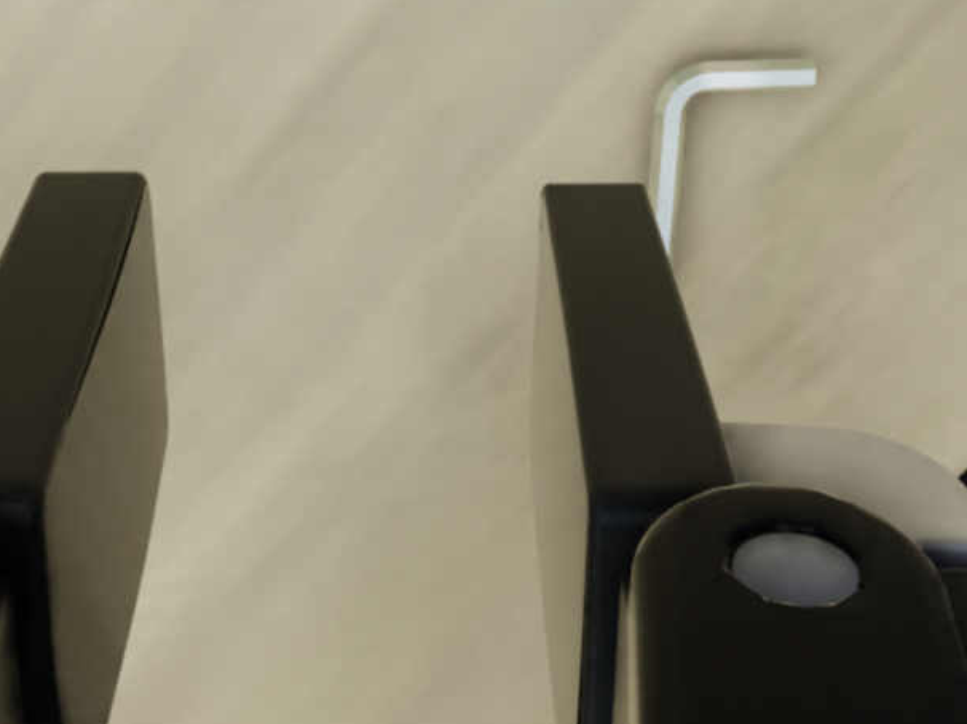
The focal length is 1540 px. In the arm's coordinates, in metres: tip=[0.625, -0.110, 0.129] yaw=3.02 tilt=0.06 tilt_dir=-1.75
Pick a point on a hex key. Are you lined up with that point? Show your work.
Hex key: at (704, 80)
Where the gripper would land: (358, 56)
Offset right in the image ~ 0.037 m
Offset up in the image ~ -0.001 m
Image right, in the arm's axes = (cos(yaw), sin(yaw)) = (cos(3.02), sin(3.02)) = (-0.993, 0.121)
Image up, in the arm's axes = (-sin(yaw), cos(yaw)) = (-0.121, -0.993)
Move = offset right * image right + offset up * image up = 0.037 * (-0.993, 0.121) + (-0.001) * (-0.121, -0.993) = (-0.037, 0.005) m
New position = tip + move = (0.625, -0.110) + (-0.037, 0.005) = (0.588, -0.105) m
Length of the move = sqrt((-0.037)**2 + 0.005**2) = 0.037 m
Lined up (within 0.02 m)? 0.037 >= 0.02, so no
